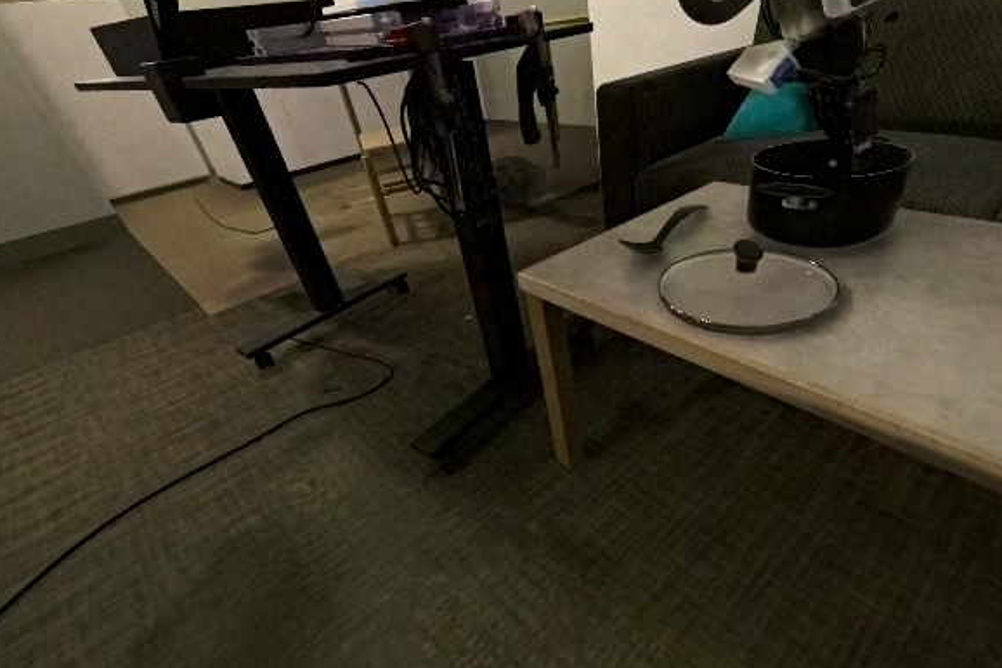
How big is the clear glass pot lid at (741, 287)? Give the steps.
Physical size ≈ 23.2 cm
Opposite edges: (657, 287), (840, 287)
Size in pixels = 840 − 657 = 183 px
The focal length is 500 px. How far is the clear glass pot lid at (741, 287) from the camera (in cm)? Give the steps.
Depth = focal length × physical size / size in pixels = 500 × 23.2 / 183 = 63.4 cm
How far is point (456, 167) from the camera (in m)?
0.772
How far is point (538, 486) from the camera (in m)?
1.034
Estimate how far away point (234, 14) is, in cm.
97.3
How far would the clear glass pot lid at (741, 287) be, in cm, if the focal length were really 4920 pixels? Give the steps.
Depth = focal length × physical size / size in pixels = 4920 × 23.2 / 183 = 623.7 cm
